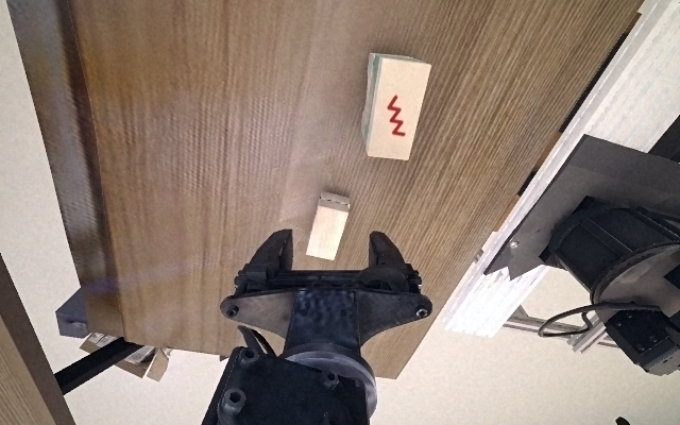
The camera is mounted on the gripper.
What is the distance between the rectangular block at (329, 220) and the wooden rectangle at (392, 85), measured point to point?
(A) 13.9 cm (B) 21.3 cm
A
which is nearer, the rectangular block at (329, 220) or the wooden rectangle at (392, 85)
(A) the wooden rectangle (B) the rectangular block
A
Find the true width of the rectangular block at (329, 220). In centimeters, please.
3.0 cm
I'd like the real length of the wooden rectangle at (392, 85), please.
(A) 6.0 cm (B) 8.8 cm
A
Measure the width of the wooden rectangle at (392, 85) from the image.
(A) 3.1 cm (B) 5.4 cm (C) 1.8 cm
A
